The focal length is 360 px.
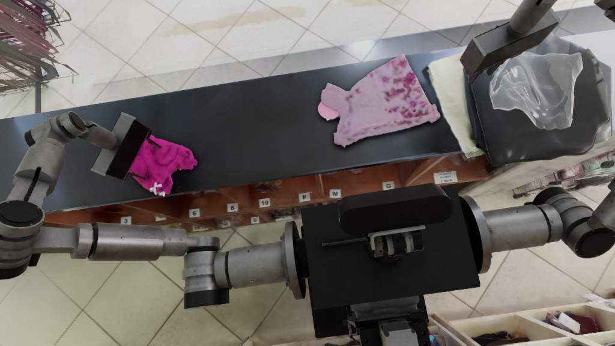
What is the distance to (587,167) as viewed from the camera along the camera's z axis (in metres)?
1.551

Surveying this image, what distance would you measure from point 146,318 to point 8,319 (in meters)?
0.814

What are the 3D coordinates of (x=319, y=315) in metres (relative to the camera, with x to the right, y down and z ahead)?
(0.052, 0.635, 1.613)

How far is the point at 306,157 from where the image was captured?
3.462 feet

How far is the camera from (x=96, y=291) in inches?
80.46

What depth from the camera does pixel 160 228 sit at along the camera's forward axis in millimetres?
696

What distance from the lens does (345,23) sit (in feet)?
7.632

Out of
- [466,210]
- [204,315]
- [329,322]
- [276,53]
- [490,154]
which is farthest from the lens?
[276,53]

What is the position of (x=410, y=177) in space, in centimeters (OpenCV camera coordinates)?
(38.2, 1.7, 134.1)

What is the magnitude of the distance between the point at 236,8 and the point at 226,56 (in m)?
0.360

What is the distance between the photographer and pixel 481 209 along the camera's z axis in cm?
199.2

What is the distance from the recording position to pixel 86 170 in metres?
1.108

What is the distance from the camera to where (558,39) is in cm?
95.5

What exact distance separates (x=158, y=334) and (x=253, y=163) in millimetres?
1432

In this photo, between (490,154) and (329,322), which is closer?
(490,154)

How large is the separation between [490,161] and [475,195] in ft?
3.775

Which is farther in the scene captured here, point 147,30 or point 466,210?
point 147,30
